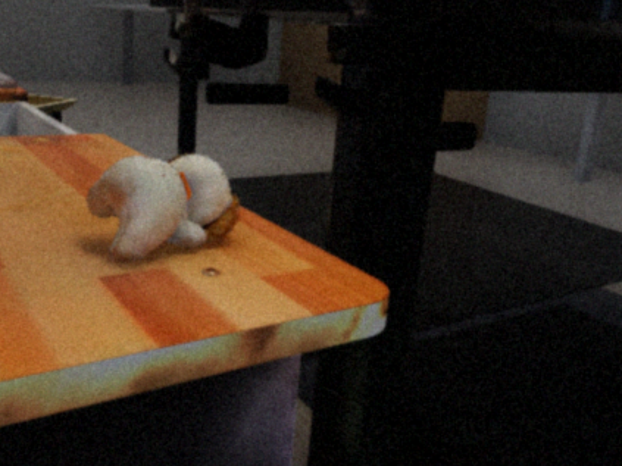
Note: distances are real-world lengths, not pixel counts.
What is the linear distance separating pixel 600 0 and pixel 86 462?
0.998ft

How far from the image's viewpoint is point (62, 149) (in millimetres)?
489

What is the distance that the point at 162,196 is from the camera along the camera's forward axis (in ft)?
0.897

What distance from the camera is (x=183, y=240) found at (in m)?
0.288

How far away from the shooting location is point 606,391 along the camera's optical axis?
1064mm

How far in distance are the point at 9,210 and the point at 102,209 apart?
7.7cm

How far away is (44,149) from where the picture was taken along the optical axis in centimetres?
48.4

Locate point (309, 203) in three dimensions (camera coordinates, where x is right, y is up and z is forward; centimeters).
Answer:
(-0.8, 11.5, 253.6)

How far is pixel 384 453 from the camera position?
66.9 centimetres

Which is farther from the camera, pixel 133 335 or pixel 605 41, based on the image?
pixel 605 41

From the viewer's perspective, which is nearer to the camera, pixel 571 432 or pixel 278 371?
pixel 278 371

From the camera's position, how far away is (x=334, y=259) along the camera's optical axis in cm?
29.8

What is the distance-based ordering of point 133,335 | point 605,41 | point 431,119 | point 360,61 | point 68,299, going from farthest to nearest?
point 605,41 > point 431,119 > point 360,61 > point 68,299 > point 133,335

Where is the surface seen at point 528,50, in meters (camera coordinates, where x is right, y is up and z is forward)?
(0.207, 0.174, 0.632)

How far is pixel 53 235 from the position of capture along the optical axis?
0.977 feet

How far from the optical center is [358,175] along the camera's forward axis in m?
0.598

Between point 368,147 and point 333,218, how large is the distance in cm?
13.8

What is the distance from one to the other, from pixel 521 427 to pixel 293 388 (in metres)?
0.735

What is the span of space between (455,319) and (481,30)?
113.0 cm

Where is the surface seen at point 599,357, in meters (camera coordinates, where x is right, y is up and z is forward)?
(0.503, -0.219, 1.174)

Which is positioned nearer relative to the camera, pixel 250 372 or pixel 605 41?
pixel 250 372

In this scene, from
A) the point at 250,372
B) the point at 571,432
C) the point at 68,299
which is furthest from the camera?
the point at 571,432

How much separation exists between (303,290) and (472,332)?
102.3cm
